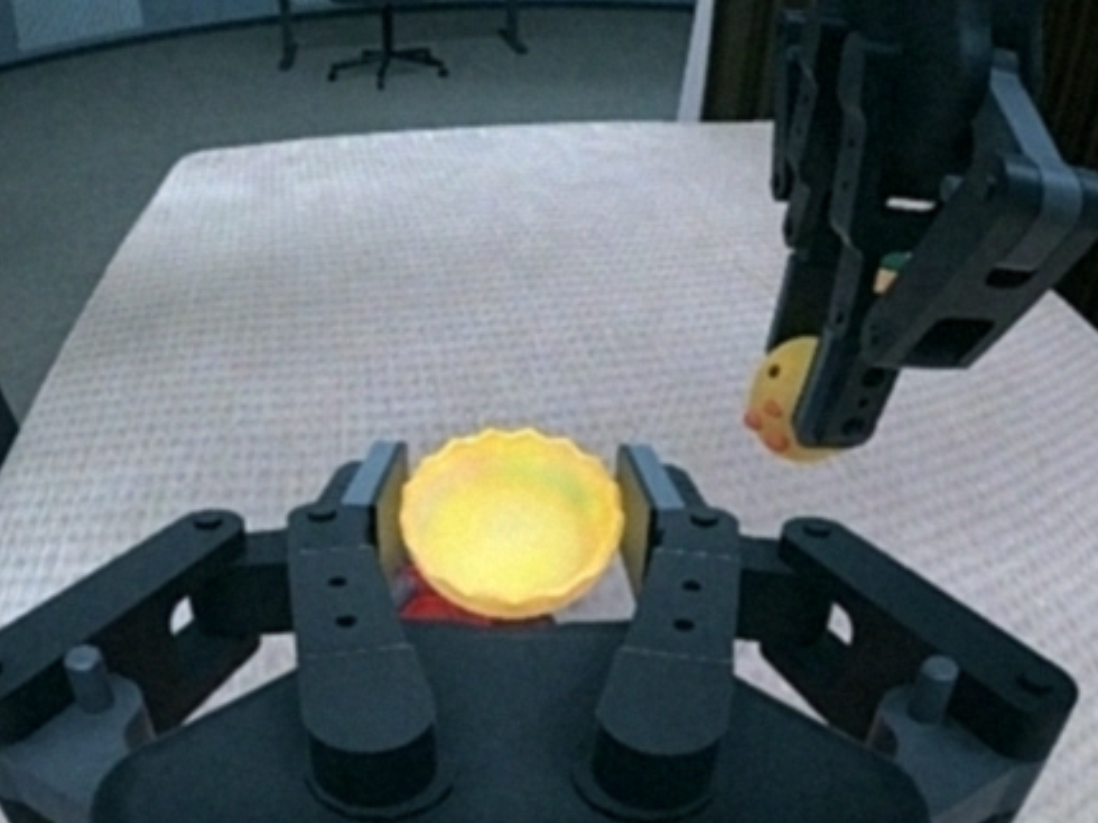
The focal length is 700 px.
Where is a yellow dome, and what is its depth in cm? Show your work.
Location: (515, 554)
Edges: (400, 523), (624, 523)
Span in pixels = 624 - 400 = 224 px
True span ≈ 4.6 cm
Depth = focal length × true span / span in pixels = 700 × 4.6 / 224 = 14.4 cm
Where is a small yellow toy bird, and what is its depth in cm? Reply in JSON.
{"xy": [780, 403], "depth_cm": 18.0}
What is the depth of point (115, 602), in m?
0.079
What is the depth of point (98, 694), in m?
0.066
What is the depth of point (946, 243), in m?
0.101
